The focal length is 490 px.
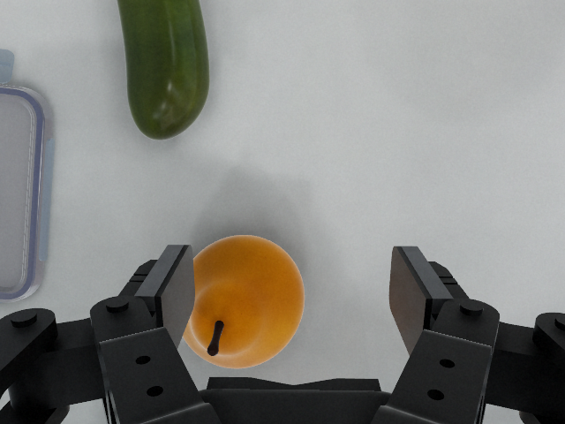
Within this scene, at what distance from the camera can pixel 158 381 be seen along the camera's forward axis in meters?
0.08

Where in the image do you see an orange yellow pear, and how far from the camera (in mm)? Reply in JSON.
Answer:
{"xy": [252, 330], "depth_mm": 213}

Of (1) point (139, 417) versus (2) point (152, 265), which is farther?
(2) point (152, 265)

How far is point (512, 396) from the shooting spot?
105 millimetres

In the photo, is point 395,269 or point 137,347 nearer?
point 137,347

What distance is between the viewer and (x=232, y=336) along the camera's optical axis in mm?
206

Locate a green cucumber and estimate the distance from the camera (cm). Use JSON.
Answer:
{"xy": [159, 79], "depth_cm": 23.3}

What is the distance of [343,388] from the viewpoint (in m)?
0.09

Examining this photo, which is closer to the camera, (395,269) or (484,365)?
(484,365)

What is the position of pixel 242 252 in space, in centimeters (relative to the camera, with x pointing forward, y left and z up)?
(23.8, 2.0, -2.0)

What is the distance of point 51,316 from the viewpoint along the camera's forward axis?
10.6cm

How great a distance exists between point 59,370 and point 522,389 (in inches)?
3.90

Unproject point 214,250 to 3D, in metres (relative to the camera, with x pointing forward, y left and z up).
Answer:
(0.243, 0.034, -0.019)

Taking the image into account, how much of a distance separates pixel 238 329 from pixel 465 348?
5.22 inches

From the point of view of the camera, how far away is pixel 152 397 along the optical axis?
0.07 m

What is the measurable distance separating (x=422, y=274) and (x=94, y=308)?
0.08m

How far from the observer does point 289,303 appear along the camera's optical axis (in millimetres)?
238

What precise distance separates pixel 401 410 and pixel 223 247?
17.8cm

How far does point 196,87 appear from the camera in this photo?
0.24 m
